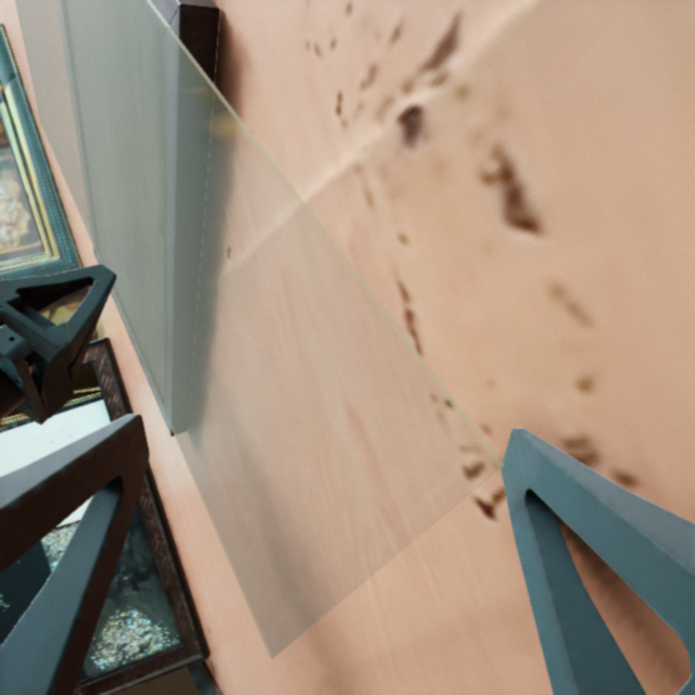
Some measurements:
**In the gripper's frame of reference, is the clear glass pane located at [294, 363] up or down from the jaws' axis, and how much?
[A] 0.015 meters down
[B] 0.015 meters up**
[A]

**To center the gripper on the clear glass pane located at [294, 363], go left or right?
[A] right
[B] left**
[B]

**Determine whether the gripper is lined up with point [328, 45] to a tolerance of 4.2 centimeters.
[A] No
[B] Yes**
[A]

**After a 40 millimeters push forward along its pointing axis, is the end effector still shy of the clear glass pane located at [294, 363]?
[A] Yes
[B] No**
[A]

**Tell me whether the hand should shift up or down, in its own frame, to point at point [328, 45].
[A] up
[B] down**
[A]

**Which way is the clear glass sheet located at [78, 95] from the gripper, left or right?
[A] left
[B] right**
[A]

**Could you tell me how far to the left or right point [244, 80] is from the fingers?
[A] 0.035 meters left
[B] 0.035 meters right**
[A]

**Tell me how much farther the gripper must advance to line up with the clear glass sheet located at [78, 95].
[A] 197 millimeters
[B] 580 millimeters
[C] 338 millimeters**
[C]

